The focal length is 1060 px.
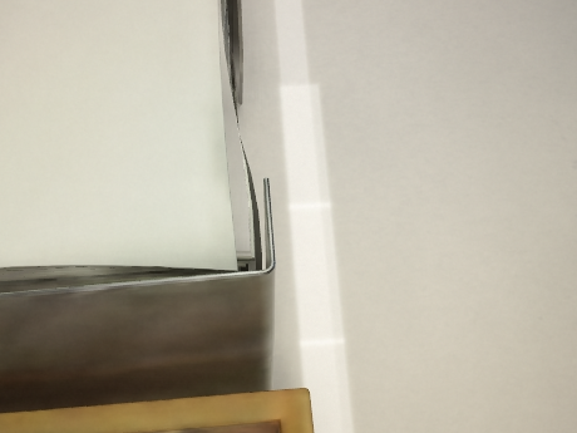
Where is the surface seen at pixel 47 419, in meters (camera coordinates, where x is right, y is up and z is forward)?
(-0.059, -0.049, 0.256)

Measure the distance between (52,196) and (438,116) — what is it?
6.85 inches

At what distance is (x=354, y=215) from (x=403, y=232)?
0.056 ft

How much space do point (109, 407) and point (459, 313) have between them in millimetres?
127

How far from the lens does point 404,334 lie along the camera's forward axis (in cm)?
33.4

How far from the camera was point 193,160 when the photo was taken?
0.798 ft

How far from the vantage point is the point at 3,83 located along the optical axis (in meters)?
0.247

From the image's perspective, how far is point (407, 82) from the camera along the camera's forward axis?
377mm

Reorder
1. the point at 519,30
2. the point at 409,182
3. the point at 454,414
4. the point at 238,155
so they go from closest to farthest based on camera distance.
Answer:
the point at 238,155
the point at 454,414
the point at 409,182
the point at 519,30

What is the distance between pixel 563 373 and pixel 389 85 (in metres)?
0.117

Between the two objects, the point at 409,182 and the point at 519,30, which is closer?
the point at 409,182

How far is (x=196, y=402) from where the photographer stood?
25.9cm

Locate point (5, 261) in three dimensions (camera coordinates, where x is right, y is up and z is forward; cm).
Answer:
(-6.1, -1.0, 22.8)

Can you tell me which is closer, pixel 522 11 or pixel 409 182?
pixel 409 182

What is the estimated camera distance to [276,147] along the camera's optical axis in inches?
14.35

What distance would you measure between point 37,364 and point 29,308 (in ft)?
0.109

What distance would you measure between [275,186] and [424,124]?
0.057m

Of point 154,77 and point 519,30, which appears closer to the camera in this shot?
point 154,77

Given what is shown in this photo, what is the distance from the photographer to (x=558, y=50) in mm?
384

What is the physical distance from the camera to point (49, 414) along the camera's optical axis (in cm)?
25.7

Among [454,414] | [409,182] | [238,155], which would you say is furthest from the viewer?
[409,182]

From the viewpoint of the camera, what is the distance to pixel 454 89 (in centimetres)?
37.6

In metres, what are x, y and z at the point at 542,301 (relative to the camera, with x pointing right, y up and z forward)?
(0.081, -0.027, 0.339)
